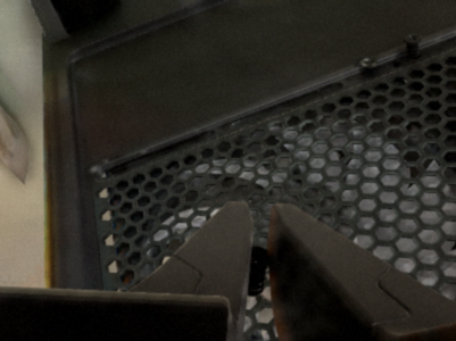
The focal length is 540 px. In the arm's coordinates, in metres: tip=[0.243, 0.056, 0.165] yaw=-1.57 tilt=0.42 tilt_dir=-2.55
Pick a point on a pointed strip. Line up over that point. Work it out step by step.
Pointed strip: pixel (3, 127)
Spot straight below the gripper: above the picture
Offset right in the picture ≈ -0.087 m
Offset up in the picture ≈ -0.132 m
Picture right, in the arm's axes = (cos(yaw), sin(yaw)) = (cos(-1.57), sin(-1.57)) = (0.001, -1.000)
Picture up, in the arm's axes = (-sin(yaw), cos(yaw)) = (1.000, 0.001)
Move = offset right * picture right + offset up * picture up = -0.087 * (0.001, -1.000) + (-0.132) * (1.000, 0.001) = (-0.132, 0.087) m
New position = tip + move = (0.243, 0.056) + (-0.132, 0.087) = (0.111, 0.143) m
Length of the move = sqrt((-0.132)^2 + 0.087^2) = 0.158 m
Lined up before moving (within 0.02 m)? 0.158 >= 0.02, so no
